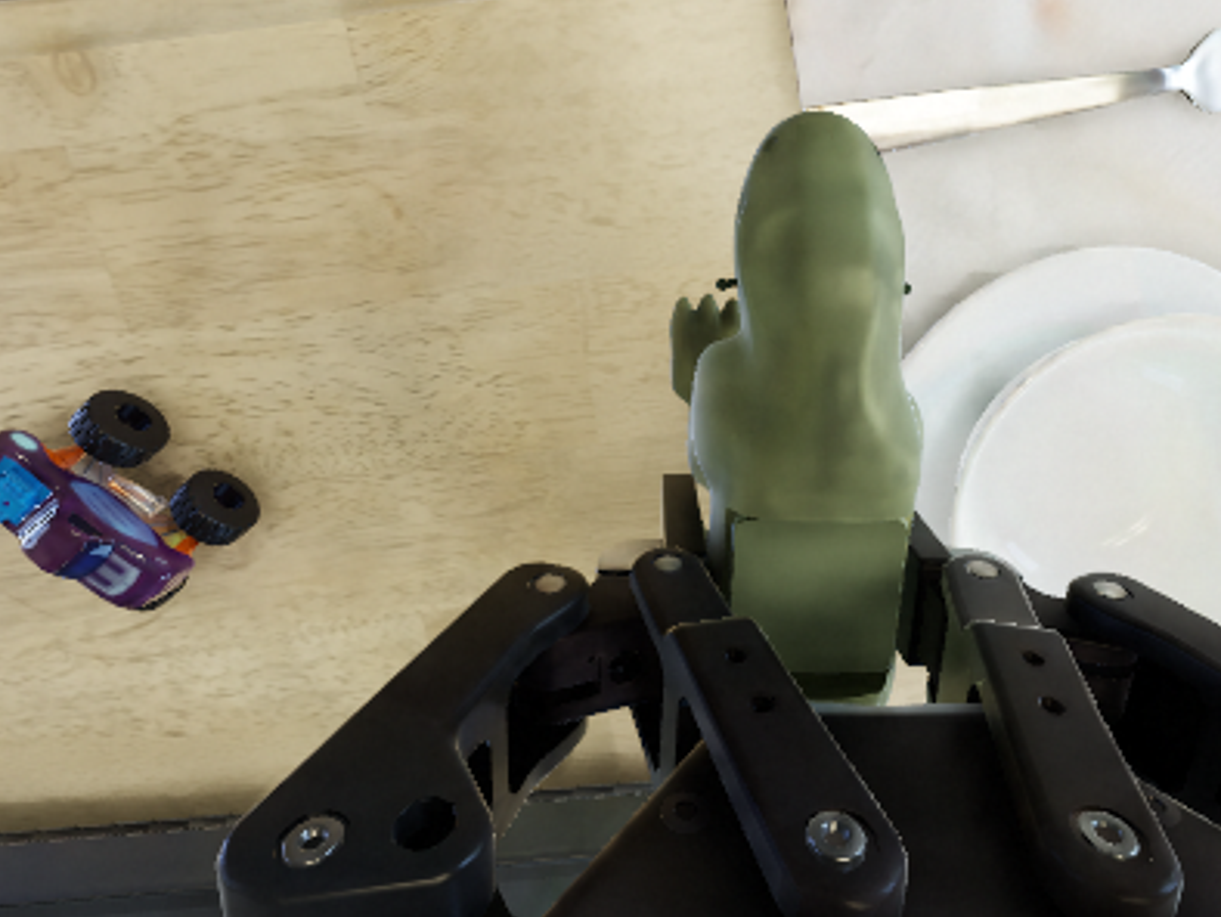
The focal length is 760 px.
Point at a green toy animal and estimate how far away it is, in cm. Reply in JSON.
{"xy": [788, 370], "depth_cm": 12.4}
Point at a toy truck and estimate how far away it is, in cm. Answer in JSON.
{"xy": [91, 528], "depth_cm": 24.0}
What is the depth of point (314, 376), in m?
0.276
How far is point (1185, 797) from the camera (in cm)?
10.8
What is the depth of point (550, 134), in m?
0.257
